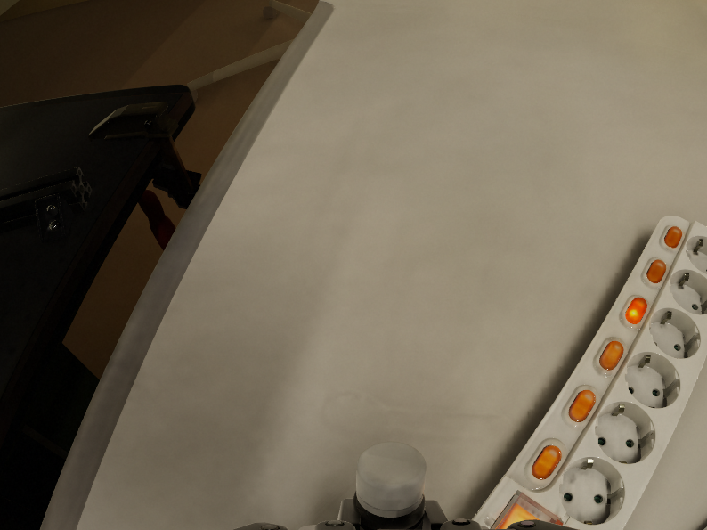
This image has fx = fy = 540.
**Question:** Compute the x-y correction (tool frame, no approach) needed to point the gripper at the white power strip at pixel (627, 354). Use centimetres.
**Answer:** Right 15.6 cm, up 6.8 cm

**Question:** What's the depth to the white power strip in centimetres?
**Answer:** Approx. 30.9 cm

